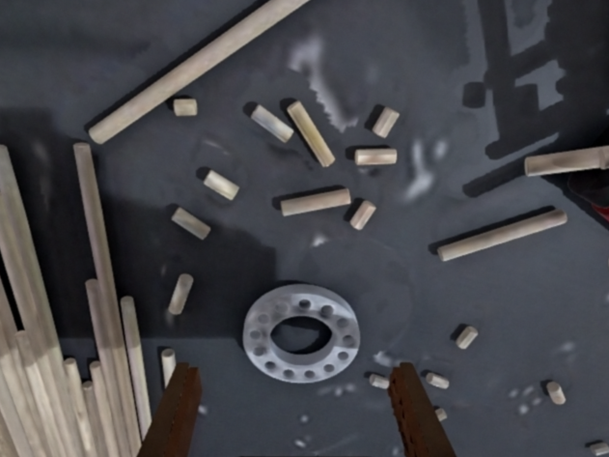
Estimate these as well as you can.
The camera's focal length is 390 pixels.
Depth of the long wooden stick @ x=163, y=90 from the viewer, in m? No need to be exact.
0.10 m
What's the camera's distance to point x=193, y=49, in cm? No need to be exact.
10 cm
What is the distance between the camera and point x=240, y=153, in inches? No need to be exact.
5 in
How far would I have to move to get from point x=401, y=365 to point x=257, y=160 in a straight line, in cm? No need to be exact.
8 cm
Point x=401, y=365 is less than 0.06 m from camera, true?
no
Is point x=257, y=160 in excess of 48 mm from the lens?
yes
